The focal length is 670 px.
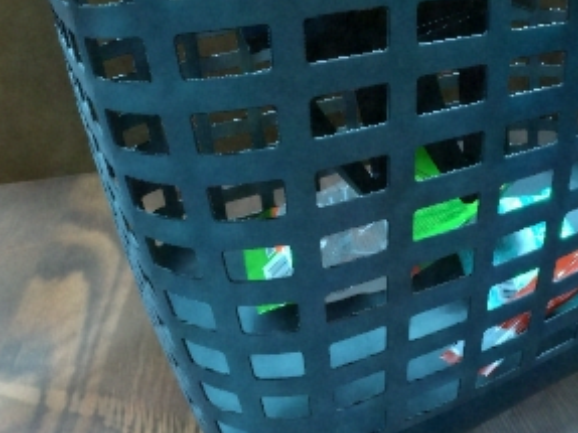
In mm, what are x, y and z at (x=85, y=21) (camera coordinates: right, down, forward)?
(-59, -56, 182)

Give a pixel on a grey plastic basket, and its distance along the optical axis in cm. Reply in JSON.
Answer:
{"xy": [367, 383], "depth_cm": 32.7}

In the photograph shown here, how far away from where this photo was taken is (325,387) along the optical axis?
241mm

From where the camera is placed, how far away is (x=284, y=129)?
0.185m

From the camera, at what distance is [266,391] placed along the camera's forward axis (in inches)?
9.46

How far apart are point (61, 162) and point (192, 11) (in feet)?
1.931

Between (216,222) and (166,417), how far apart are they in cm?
19.5

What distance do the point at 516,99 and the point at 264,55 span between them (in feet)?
0.834

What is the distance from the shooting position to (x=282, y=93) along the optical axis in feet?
0.590

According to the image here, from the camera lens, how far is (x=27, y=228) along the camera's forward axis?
600mm

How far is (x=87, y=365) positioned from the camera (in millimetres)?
405

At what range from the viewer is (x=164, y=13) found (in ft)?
0.546

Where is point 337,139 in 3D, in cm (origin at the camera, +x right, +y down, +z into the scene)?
(1.4, -2.2, 19.3)

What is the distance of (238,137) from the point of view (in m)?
0.708
